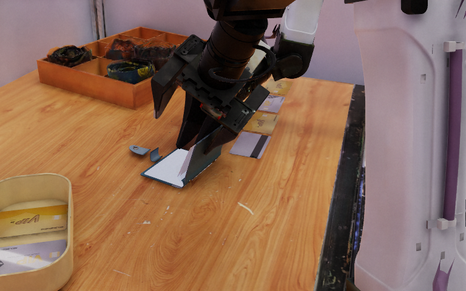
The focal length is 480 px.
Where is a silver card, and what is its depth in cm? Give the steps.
Pixel: (247, 139)
Edges: (235, 142), (265, 147)
Apparent size = √((265 - 235)² + (147 - 142)²) = 30 px
Actual size ≈ 5.3 cm
Depth = focal length × actual size / apparent size = 480 × 5.3 / 30 = 84.8 cm
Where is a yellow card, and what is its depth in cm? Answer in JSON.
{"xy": [28, 224], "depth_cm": 60.2}
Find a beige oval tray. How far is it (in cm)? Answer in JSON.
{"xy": [56, 184], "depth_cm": 64.3}
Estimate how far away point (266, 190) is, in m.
0.71
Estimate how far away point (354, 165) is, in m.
0.81
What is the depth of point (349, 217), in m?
0.68
